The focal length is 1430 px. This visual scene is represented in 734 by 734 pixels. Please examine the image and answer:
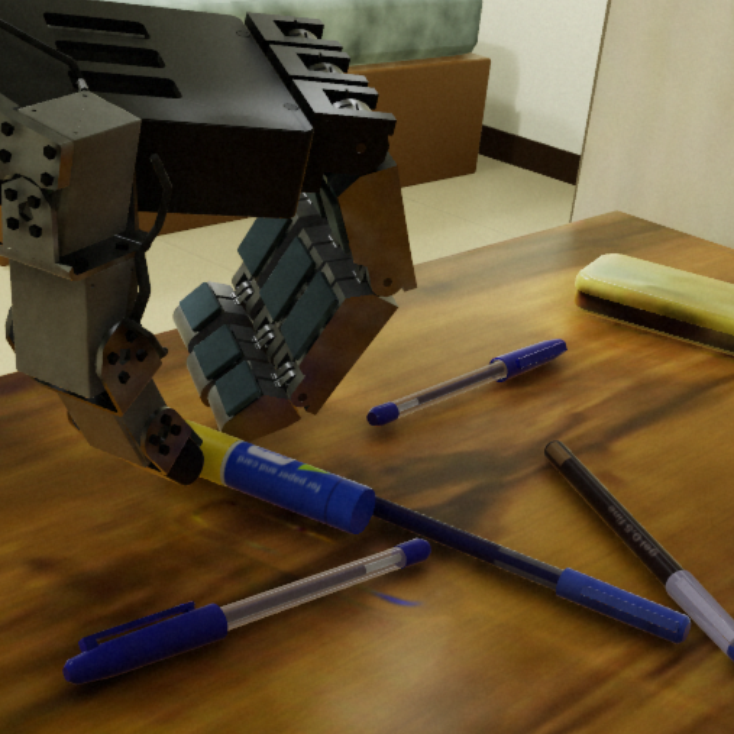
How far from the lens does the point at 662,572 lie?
0.51 metres

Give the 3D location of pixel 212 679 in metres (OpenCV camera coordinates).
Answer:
(-0.048, 0.097, 0.439)

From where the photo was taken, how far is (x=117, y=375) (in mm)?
463

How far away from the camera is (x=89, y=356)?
455 millimetres

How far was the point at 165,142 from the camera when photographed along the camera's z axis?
47.7 cm

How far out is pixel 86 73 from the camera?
49.1 cm

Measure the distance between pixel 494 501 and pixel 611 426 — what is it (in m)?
0.10

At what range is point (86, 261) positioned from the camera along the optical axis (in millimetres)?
445

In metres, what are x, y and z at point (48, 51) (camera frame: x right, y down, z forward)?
(-0.104, -0.103, 0.482)

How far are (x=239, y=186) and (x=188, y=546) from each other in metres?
0.13

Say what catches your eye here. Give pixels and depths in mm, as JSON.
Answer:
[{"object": "clear pen", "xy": [377, 565], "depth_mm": 497}, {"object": "pale yellow case", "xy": [671, 309], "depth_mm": 754}, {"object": "black pen", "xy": [637, 540], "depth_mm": 531}]

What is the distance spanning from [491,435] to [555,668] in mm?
177

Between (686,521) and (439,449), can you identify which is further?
(439,449)

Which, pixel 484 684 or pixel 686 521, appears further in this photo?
pixel 686 521

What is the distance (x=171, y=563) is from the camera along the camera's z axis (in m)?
0.50

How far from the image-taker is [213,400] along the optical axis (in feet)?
1.90

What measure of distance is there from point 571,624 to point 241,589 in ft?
0.38
